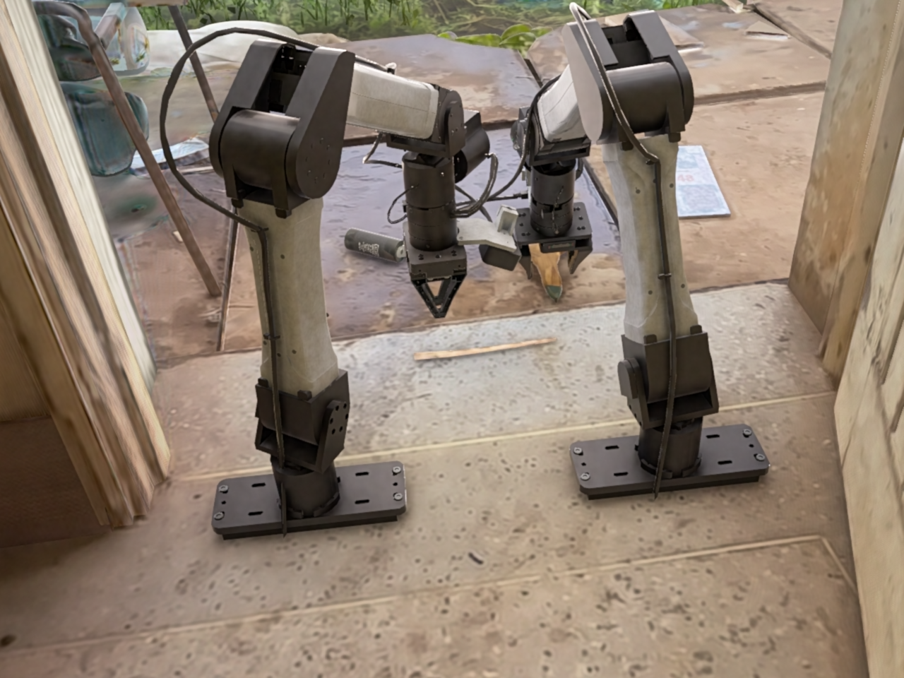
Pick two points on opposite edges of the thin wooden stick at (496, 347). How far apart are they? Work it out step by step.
Real span ~ 17.8 cm
Edges: (414, 356), (552, 341)
Span in the image = sqrt((552 - 414)**2 + (356 - 341)**2) = 139 px
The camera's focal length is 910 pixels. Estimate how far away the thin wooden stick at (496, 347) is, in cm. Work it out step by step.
Distance from the camera = focal length * real span / span in the image = 910 * 17.8 / 139 = 116.5 cm
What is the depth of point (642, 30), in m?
0.87
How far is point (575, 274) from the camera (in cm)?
130.2
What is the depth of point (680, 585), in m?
0.85
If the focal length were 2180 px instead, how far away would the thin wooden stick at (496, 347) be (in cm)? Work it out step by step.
Distance from the camera = focal length * real span / span in the image = 2180 * 17.8 / 139 = 279.2 cm
